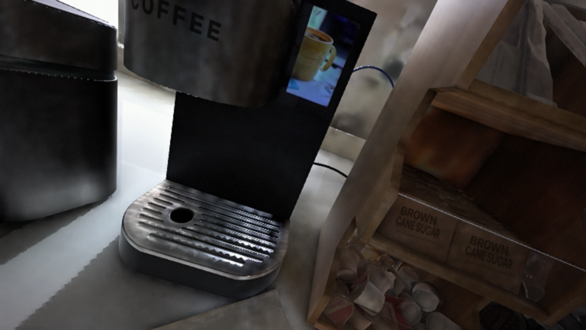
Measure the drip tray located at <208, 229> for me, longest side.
Estimated 19.6 cm.
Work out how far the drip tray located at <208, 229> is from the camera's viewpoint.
I'd say 25.4 cm.
